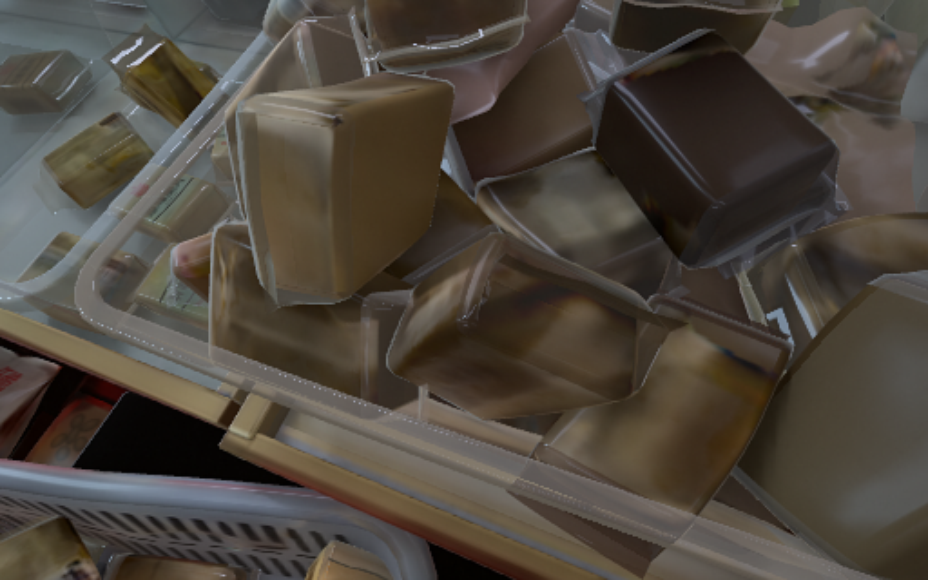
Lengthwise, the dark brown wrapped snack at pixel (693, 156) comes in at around 7.4 cm.
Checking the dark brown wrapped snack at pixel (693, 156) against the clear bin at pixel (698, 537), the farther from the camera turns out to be the dark brown wrapped snack.
